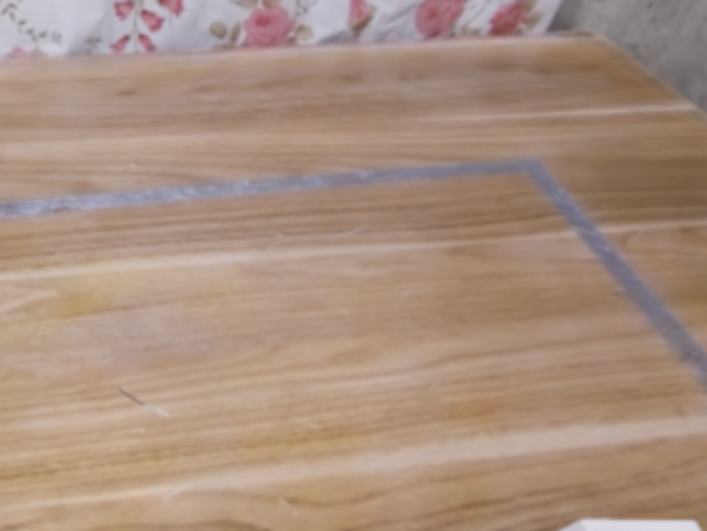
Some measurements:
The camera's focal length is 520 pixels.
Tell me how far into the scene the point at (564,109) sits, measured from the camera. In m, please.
The depth is 0.657 m.
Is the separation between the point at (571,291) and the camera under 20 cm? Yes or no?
no
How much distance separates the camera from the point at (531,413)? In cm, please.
About 36.2 cm from the camera.
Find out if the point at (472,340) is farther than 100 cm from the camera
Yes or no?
no
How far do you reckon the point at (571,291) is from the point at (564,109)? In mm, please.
approx 275 mm
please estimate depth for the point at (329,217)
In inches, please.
17.9 in or so.
